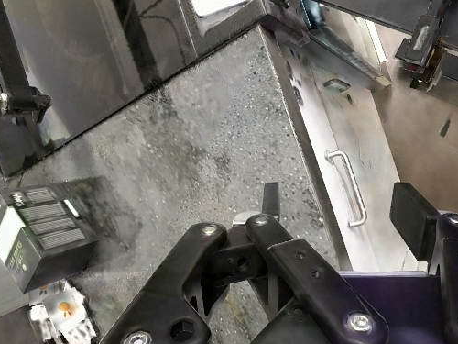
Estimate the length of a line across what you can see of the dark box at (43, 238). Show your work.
Real size ≈ 15.7 cm
Edge pixels: (13, 188), (67, 276)
Size in the image = √((67 − 13)² + (276 − 188)²) = 103 px
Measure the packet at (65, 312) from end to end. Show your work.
Real size ≈ 5.5 cm
Edge pixels: (58, 293), (71, 324)
Size in the image = √((71 − 58)² + (324 − 293)²) = 34 px
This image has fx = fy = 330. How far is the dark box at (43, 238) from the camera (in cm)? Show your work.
Depth = focal length × real size / size in the image = 330 × 15.7 / 103 = 50.3 cm
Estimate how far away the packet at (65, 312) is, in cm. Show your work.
Depth = focal length × real size / size in the image = 330 × 5.5 / 34 = 53.4 cm
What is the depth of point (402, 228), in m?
0.153
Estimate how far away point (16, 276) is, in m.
0.480
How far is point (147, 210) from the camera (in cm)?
46.1
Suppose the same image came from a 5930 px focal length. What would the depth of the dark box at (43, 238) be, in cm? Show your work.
Depth = focal length × real size / size in the image = 5930 × 15.7 / 103 = 903.9 cm
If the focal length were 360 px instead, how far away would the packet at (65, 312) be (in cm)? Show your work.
Depth = focal length × real size / size in the image = 360 × 5.5 / 34 = 58.2 cm
